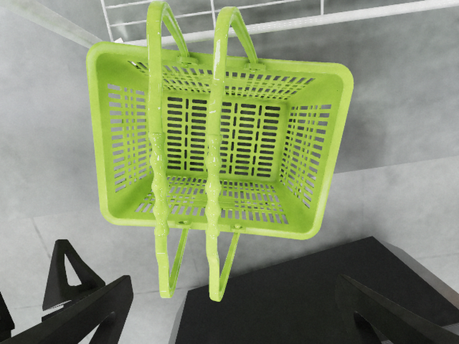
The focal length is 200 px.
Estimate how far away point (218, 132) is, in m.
0.137
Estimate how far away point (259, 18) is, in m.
0.399
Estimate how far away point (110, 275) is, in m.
0.569
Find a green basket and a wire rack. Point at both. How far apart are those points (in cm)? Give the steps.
Green basket: pixel (308, 221), depth: about 33.2 cm
Wire rack: pixel (289, 24), depth: about 30.7 cm
Difference in the image plane: about 30.9 cm
Depth difference = 33.2 - 30.7 = 2.5 cm
Distance = sqrt(difference in the image plane^2 + depth difference^2) = sqrt(30.9^2 + 2.5^2) = 31.0 cm
